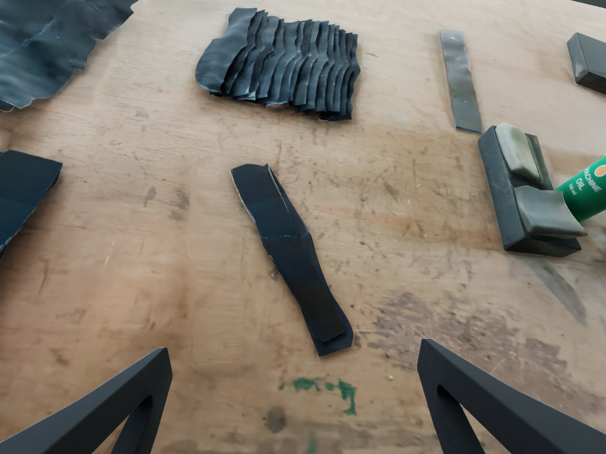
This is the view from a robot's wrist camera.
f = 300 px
the depth at the grey curved block at [540, 213]? (Unit: m) Use a full sentence. Answer: The range from the camera to the grey curved block at [540, 213] is 0.325 metres.
i need the depth for the dark rectangular block at [511, 230]
(Unit: m) Use a full sentence. Answer: The distance between the lens and the dark rectangular block at [511, 230] is 0.337 metres.
From this vantage point, how far off is the point at [327, 229]? (Unit: m) Use a full sentence. Answer: The scene depth at the point at [327, 229] is 0.315 metres.
I'd like to know which is nearer the camera: the point at [216, 72] or the narrow black strip at [303, 288]. Use a full sentence. Answer: Of the point at [216, 72] and the narrow black strip at [303, 288], the lower depth value goes to the narrow black strip at [303, 288].
Distance, the grey curved block at [540, 213] to the dark rectangular block at [511, 230]? (Unit: m) Use a full sentence. Answer: The distance from the grey curved block at [540, 213] to the dark rectangular block at [511, 230] is 0.031 metres.
Can you tell if the point at [574, 41] is closer to the camera than the point at [420, 80]? Reply YES or NO. Answer: NO
i need the depth for the point at [338, 148]
(Unit: m) Use a full sentence. Answer: The camera is separated from the point at [338, 148] by 0.375 metres.
Give the depth of the point at [486, 61] relative to the camera. (Unit: m) Use a full sentence. Answer: In camera coordinates, the point at [486, 61] has a depth of 0.540 metres.
